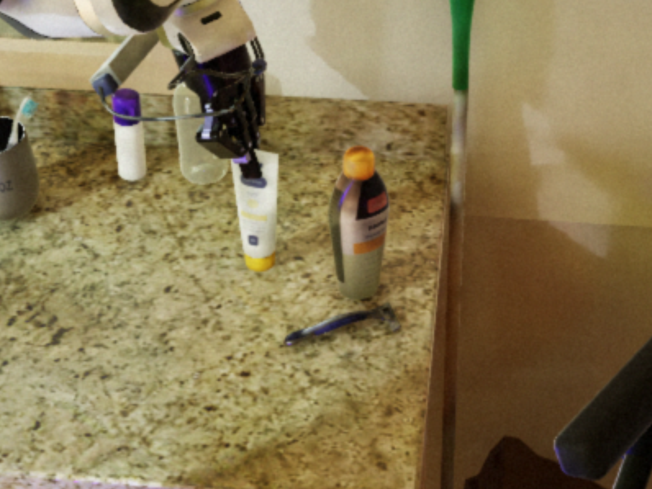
the bottle seen at (361,277) width estimate (m) ... 0.06
the white lotion tube seen at (251,219) camera depth (m) ... 1.45
